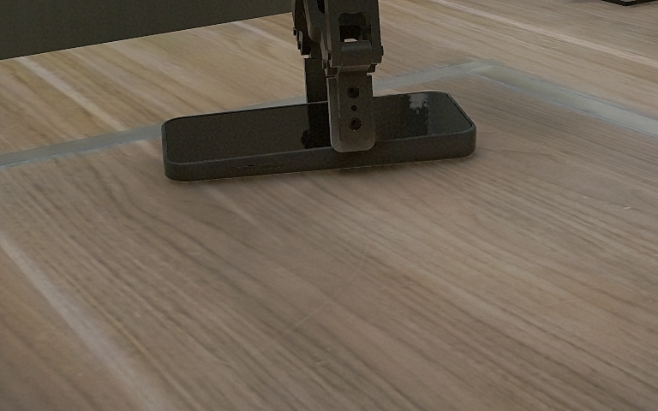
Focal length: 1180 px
Q1. Point x=457, y=304 is how far from the camera? (in mm) Use a full sentence.
A1. Relative to the camera, point x=457, y=304 sits at a depth of 467 millimeters.

Q2. For this image, determine the depth of the black phone located at x=247, y=150. (in mm) Use a full sentence.
A2. The black phone located at x=247, y=150 has a depth from the camera of 610 millimeters.

Q3. Estimate the distance that separates the black phone located at x=247, y=150 and point x=457, y=304. (in mm) Use a full sentence.
A3. A string stretched from the black phone located at x=247, y=150 to point x=457, y=304 would measure 184 millimeters.

